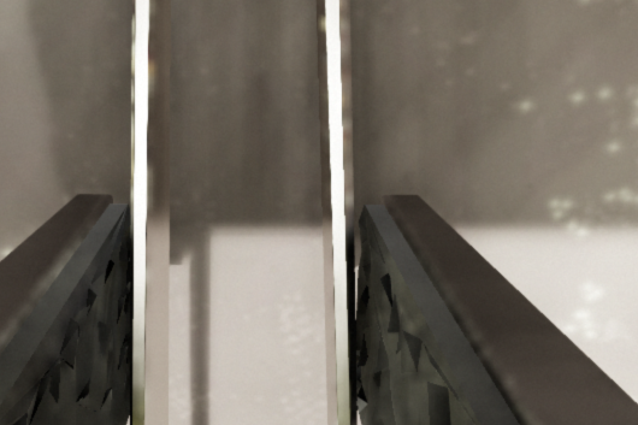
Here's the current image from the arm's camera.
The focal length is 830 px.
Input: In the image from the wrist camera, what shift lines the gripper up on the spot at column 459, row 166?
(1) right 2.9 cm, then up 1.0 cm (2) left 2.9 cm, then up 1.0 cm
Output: (1)
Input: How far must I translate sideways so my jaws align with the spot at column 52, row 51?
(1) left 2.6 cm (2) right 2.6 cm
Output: (1)
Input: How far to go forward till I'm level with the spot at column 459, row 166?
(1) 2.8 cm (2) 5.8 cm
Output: (1)
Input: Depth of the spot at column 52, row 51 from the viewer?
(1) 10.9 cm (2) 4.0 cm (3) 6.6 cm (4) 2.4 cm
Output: (1)
